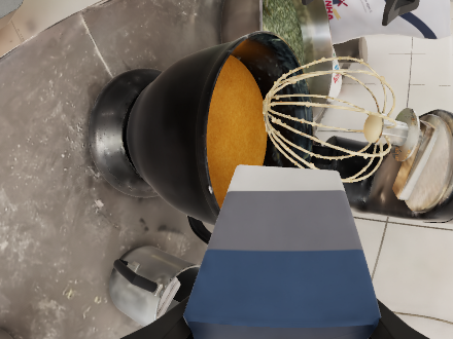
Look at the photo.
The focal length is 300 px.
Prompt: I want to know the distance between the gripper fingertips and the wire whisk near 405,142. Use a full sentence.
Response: Measured at the fingertips, my distance to the wire whisk near 405,142 is 23.3 cm.

